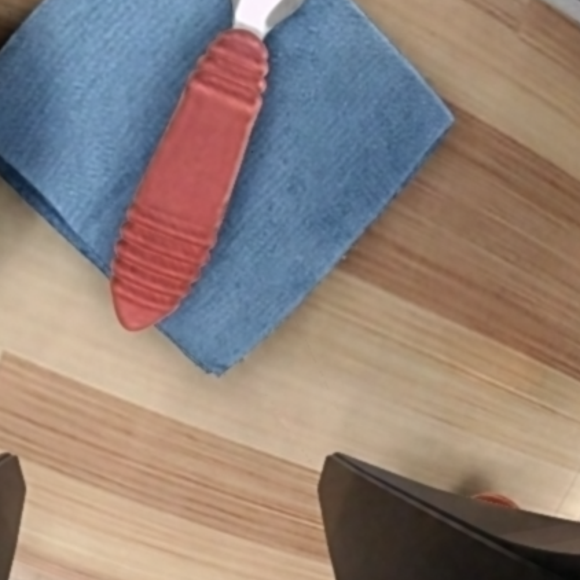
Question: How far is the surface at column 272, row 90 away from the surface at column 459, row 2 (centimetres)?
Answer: 7.1 cm

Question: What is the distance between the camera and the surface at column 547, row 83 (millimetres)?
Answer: 193 mm

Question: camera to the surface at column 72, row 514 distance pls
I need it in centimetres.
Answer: 18.5 cm

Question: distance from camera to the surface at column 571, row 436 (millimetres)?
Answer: 219 mm

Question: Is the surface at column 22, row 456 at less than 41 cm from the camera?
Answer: yes

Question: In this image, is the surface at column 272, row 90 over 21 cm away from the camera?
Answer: no

